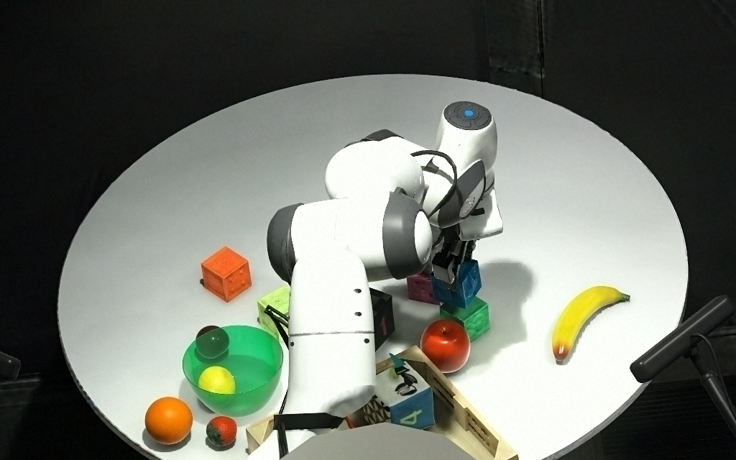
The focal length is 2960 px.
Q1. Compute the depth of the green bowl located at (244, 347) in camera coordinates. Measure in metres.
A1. 4.54 meters

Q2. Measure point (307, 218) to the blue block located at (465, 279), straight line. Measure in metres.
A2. 0.68 meters

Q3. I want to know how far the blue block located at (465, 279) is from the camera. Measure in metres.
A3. 4.47 meters

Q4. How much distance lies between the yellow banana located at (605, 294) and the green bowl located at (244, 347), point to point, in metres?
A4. 0.56 meters

